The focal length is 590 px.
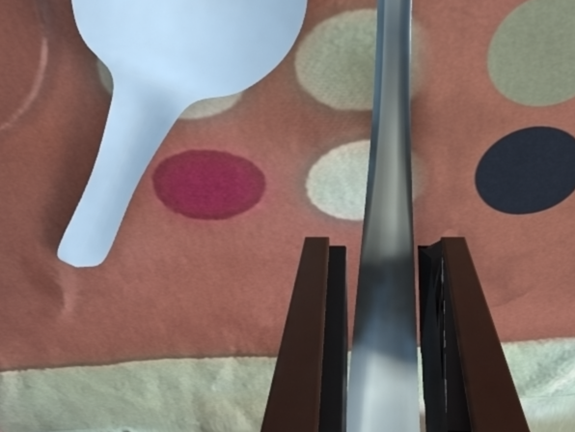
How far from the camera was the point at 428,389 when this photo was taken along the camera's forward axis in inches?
3.90

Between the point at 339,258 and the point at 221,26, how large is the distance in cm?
9.2

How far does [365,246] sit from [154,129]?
0.106 meters

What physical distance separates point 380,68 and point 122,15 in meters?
0.099

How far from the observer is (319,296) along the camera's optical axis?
3.67 inches

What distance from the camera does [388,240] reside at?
3.94 inches

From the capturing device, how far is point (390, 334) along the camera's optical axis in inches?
4.36

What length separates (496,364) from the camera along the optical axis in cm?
8.1

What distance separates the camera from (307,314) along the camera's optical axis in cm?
9.1

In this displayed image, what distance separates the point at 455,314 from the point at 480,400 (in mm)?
15

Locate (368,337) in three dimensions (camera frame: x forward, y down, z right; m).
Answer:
(0.112, 0.023, 0.015)

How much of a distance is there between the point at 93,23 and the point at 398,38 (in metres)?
0.103

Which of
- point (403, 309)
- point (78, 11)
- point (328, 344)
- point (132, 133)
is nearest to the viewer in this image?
point (328, 344)

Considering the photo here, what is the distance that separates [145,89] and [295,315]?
0.353 feet

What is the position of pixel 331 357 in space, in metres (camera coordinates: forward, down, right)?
(0.085, 0.020, 0.006)

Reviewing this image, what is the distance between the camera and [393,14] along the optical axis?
7.9cm

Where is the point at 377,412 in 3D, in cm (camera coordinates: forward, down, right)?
(12.2, 3.9, 1.9)

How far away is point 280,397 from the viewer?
0.080 m

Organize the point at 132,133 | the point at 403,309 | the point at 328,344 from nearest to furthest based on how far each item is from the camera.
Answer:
the point at 328,344 < the point at 403,309 < the point at 132,133

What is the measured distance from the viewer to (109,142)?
0.190 m

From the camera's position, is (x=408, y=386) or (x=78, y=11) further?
(x=78, y=11)
